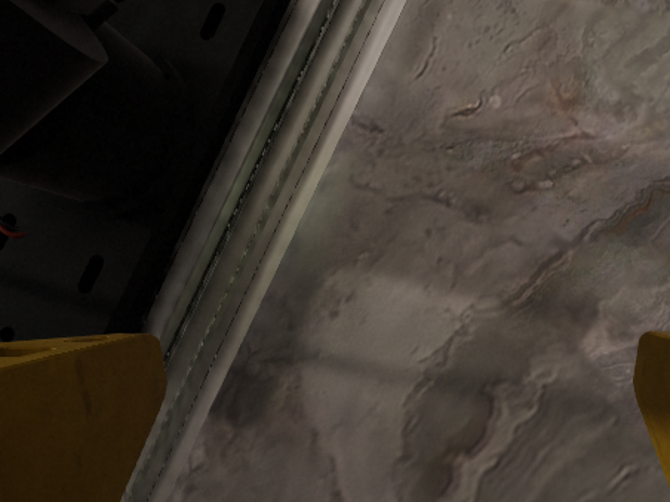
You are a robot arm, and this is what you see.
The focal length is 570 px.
<question>Which way is pixel (267, 245) from the gripper, left or right?</question>
<answer>left</answer>
<question>Pixel (107, 308) left of the gripper? (yes/no)</question>
<answer>Yes</answer>
<question>Determine the axial distance between the fingertips and pixel (107, 308). Measure in inches. Just the number.</question>
<answer>4.0</answer>
